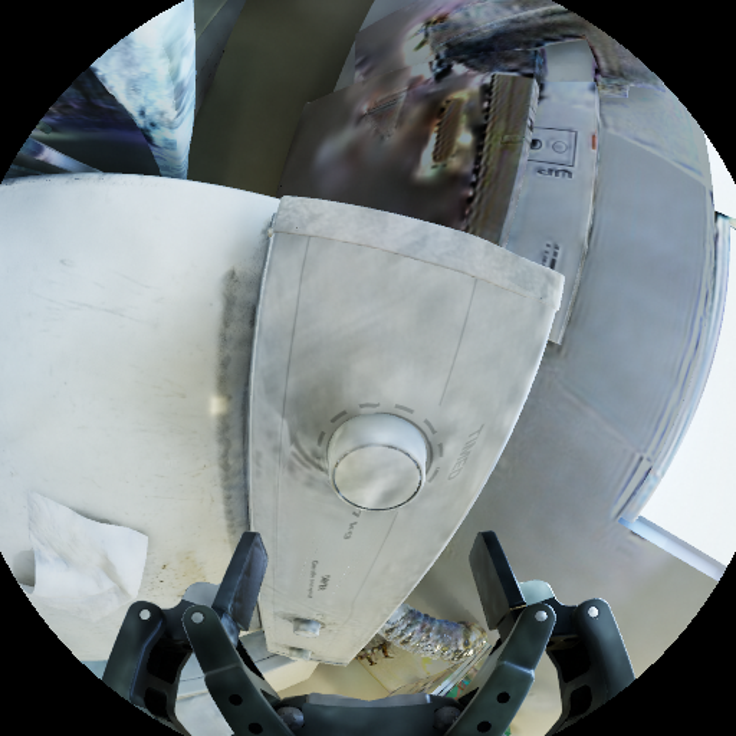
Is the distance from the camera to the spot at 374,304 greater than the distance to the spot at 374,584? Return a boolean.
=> false
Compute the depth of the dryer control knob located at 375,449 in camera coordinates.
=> 14.1 cm
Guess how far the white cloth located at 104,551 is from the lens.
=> 14.3 cm
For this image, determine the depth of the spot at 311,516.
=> 19.3 cm
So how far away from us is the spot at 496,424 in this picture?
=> 16.2 cm
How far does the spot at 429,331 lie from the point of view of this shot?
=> 14.6 cm
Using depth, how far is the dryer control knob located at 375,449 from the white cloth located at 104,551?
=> 28.8 cm
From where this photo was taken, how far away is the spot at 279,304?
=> 14.5 cm
